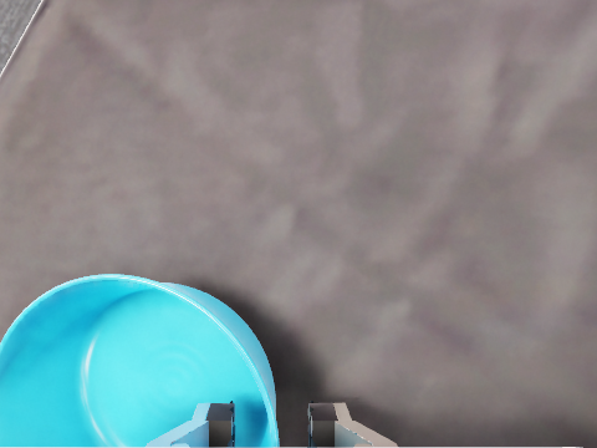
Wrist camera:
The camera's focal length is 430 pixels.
Q1. How far away does the surface at (244,75) sit from the point where this was shot? I need it in millimeters.
A1. 189 millimetres

Q2. From the viewpoint of this shot, is the surface at (462,203) under 280 millimetres away? Reply YES or NO.
A2. YES

Q3. Under 270 millimetres from the camera, the surface at (323,50)? Reply YES or NO.
A3. YES

Q4. What's the distance to the surface at (327,197) from the camera position? I need it in millimeters.
A4. 185 millimetres

Q5. Tell me the distance from the viewpoint to the surface at (488,308). I need it in millimeters.
A5. 177 millimetres

Q6. Distance of the surface at (180,341) from the lens? I need it in millimeters.
A6. 195 millimetres

